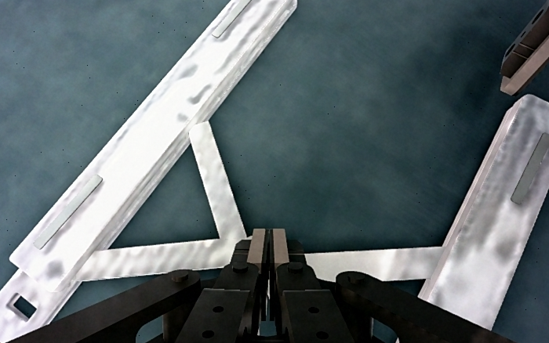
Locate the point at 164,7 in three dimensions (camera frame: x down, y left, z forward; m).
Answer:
(-0.109, 0.073, 0.229)

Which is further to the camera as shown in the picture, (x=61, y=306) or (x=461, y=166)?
(x=461, y=166)

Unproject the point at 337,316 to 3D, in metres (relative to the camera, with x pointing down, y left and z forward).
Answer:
(0.033, -0.014, 0.078)

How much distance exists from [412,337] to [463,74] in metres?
0.182

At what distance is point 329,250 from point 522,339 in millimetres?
97

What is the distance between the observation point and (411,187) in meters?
0.189

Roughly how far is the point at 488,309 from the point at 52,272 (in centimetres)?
19.6

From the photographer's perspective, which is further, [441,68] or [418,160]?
[441,68]

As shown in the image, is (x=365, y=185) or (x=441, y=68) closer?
(x=365, y=185)

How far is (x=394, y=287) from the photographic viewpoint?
10.1cm

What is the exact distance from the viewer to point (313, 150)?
19.6 centimetres

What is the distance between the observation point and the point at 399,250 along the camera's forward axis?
0.559 ft

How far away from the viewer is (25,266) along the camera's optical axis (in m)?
0.157

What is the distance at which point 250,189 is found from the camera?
0.188 m

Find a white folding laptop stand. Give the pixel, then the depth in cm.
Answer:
(135, 165), 17.4 cm

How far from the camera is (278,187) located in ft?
0.618

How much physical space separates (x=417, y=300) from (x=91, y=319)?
0.084 metres

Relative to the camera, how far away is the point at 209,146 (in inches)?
7.39
